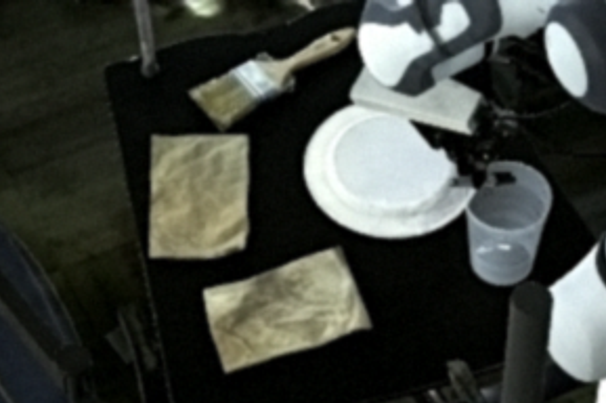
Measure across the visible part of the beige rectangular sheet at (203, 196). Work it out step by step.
Real span ≈ 10.3 cm
Edges: (151, 196), (247, 196)
Span in pixels = 247 - 151 = 96 px
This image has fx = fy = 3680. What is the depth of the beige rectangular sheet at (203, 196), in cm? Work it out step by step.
Distance from the camera = focal length * real span / span in pixels = 3680 * 10.3 / 96 = 394.8 cm
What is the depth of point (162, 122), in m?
4.030
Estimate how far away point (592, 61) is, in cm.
306.9
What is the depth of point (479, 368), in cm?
385.5
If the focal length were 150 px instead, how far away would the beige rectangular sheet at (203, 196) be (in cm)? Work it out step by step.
Distance from the camera = focal length * real span / span in pixels = 150 * 10.3 / 96 = 16.1 cm
